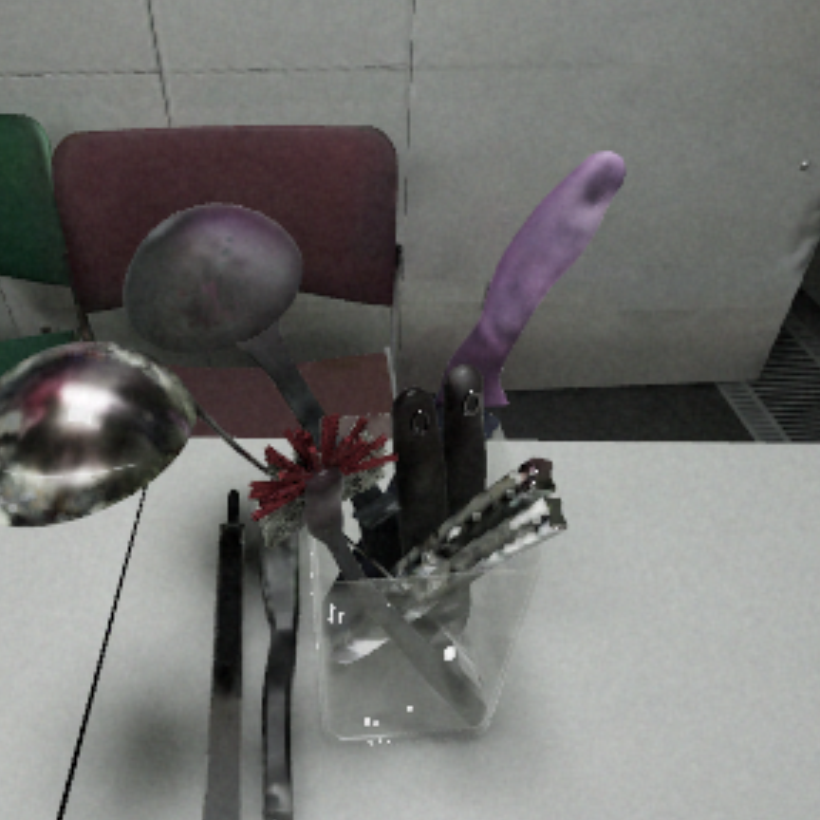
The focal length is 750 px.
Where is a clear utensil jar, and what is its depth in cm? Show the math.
Location: (380, 690)
Edges: (316, 640), (514, 647)
Apparent size = √((514 − 316)² + (647 − 640)²) = 198 px
Real size ≈ 9.7 cm
Distance = focal length × real size ÷ apparent size = 750 × 9.7 ÷ 198 = 36.7 cm
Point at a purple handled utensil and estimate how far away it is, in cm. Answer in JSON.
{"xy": [576, 197], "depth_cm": 33.3}
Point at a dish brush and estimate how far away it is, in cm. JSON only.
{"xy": [297, 496], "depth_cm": 29.6}
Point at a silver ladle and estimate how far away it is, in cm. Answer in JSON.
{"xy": [46, 422], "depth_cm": 25.1}
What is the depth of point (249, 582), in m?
0.507
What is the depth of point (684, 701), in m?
0.442
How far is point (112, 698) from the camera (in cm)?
44.6
